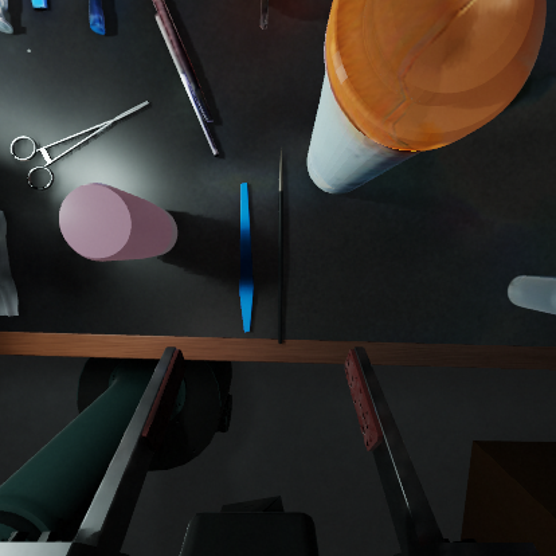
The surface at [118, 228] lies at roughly 0.137 meters from the camera.
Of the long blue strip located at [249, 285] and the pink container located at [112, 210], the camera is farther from the long blue strip.
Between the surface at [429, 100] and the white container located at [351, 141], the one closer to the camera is the surface at [429, 100].
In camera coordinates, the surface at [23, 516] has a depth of 0.331 meters.
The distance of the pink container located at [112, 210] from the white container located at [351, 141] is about 0.140 meters.
